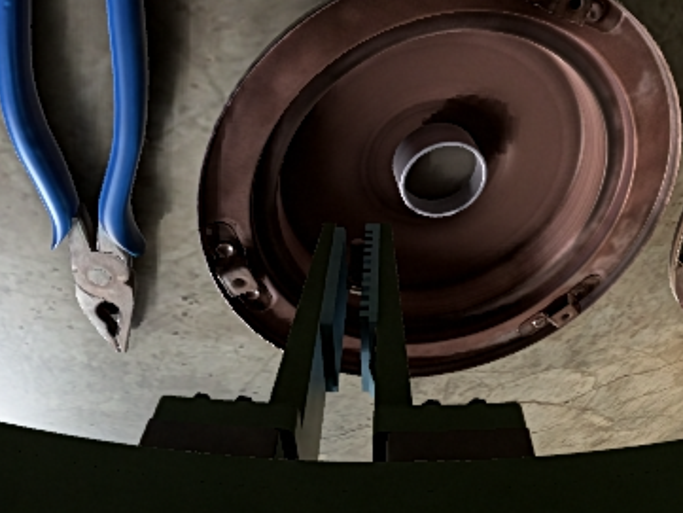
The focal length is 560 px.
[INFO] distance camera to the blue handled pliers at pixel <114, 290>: 24.5 centimetres
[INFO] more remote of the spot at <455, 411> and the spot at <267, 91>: the spot at <267, 91>
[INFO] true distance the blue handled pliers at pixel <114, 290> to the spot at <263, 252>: 8.1 centimetres
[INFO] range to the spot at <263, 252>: 21.9 centimetres
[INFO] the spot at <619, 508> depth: 6.8 centimetres
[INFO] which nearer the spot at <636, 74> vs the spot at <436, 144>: the spot at <636, 74>
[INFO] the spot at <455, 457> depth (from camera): 8.3 centimetres
